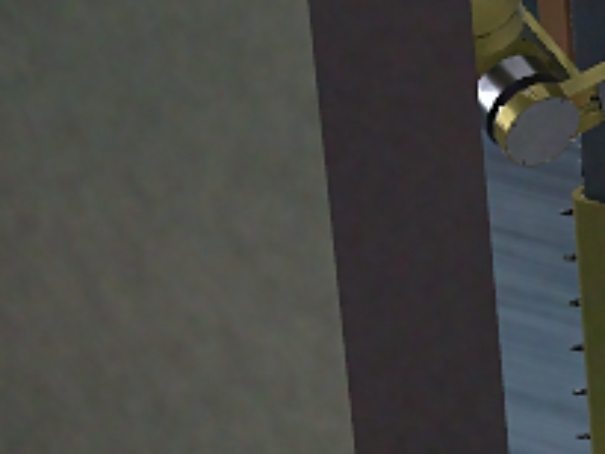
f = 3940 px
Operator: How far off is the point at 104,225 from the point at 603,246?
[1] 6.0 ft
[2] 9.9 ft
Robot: 1
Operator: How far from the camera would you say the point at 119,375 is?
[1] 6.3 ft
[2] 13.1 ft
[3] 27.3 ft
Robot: 1
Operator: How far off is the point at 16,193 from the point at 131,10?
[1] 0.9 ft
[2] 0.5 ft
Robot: 2
